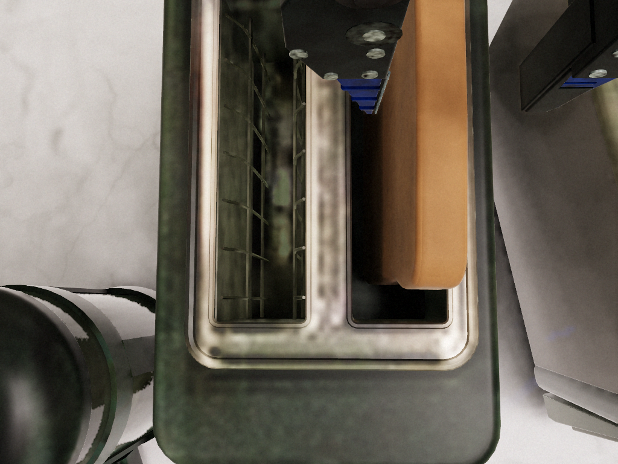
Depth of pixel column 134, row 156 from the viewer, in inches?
From the viewpoint of this photo, pixel column 134, row 156 is 17.7 inches away.
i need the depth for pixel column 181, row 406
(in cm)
The estimated depth of pixel column 181, row 406 from the camera is 23.9 centimetres.
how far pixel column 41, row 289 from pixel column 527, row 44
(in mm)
The segment joining pixel column 41, row 289 and pixel column 527, row 44 has a length of 246 millimetres.
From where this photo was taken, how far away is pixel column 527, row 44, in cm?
From the lens, pixel column 527, row 44 is about 28.6 centimetres away.
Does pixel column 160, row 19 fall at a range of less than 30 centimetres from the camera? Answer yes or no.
no
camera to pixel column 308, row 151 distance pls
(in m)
In camera coordinates, pixel column 308, row 151 has a depth of 0.244 metres.
